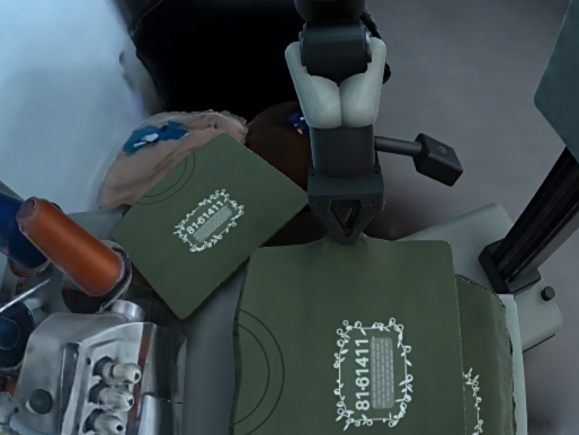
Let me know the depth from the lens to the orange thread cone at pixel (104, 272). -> approximately 0.51 meters
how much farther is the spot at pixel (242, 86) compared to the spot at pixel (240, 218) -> approximately 0.48 meters
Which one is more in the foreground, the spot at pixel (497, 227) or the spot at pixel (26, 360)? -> the spot at pixel (26, 360)
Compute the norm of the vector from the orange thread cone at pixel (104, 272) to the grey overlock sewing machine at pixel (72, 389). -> approximately 0.20 meters
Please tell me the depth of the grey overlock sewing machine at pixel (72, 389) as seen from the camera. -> approximately 0.35 meters
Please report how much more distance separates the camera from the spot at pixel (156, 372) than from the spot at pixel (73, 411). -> approximately 0.14 meters
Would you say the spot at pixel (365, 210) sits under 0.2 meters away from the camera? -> no
